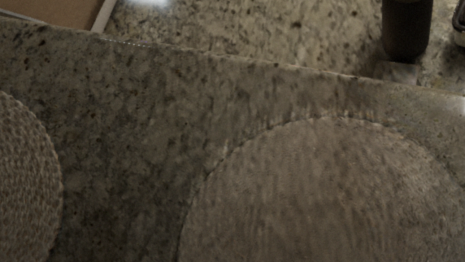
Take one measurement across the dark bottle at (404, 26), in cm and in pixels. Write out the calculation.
Actual span ≈ 6.9 cm
Opposite edges: (382, 26), (430, 26)
Span in pixels = 430 - 382 = 48 px
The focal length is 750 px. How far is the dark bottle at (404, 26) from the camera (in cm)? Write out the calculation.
Distance from the camera = focal length · actual span / span in pixels = 750 · 6.9 / 48 = 107.8 cm
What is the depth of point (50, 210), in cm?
103.1
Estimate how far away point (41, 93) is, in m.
1.085
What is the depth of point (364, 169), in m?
0.979
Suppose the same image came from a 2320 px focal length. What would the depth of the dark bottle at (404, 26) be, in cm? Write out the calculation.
Distance from the camera = focal length · actual span / span in pixels = 2320 · 6.9 / 48 = 333.5 cm
